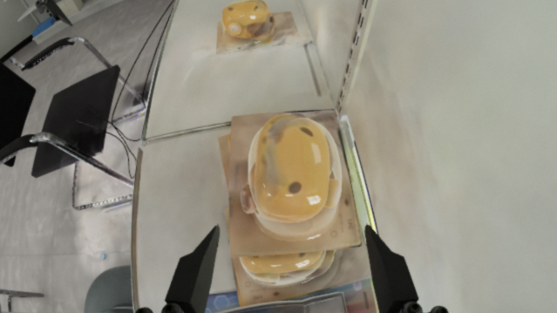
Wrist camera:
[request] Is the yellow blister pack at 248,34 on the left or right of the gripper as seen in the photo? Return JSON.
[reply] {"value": "left"}
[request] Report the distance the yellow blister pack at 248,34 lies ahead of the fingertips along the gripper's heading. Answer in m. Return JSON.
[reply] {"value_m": 0.384}
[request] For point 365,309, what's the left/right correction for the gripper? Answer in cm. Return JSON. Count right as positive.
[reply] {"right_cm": 8.7}
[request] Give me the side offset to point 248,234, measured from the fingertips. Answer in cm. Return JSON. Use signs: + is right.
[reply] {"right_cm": -3.9}
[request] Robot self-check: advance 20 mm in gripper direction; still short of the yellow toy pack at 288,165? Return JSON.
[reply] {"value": true}
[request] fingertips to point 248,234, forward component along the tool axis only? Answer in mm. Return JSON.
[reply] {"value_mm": 50}
